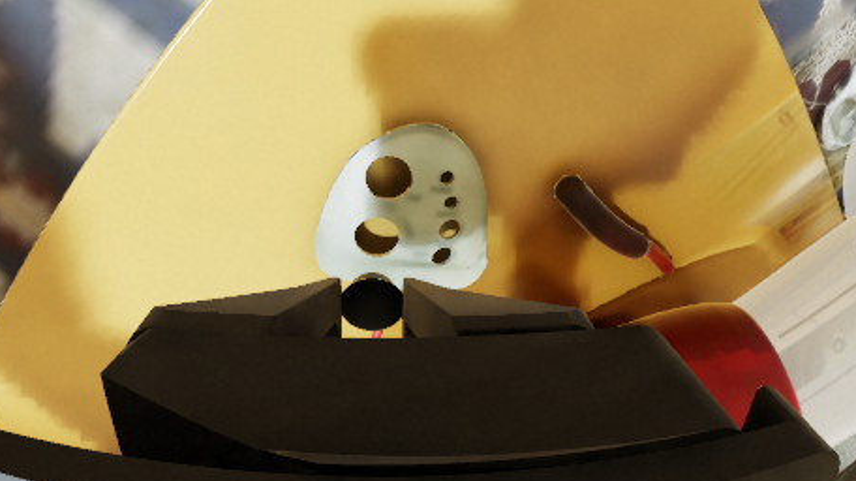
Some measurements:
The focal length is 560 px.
Ignoring left-right and up-down, how far ahead of the fingers along the gripper's pointing direction is the white plastic plate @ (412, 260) in meters? A rough figure will do.
0.04 m along the approach axis.
Which way to the white plastic plate from the tool tip, left or right?
That's right.
